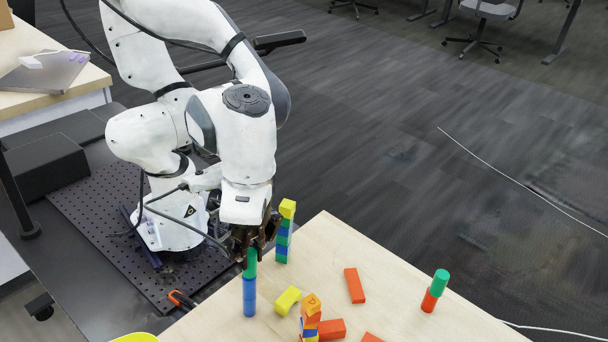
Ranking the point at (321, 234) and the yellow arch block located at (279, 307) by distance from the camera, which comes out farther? The point at (321, 234)
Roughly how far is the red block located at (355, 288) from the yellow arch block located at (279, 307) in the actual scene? 18.4 centimetres
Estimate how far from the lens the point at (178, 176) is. 99.9 centimetres
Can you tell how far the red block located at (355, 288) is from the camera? 99.2 centimetres
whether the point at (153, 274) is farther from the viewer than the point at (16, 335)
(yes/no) No
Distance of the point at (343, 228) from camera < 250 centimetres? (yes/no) Yes
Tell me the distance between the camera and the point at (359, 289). 99.1 centimetres
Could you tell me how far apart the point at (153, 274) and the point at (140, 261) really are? 6.1 centimetres
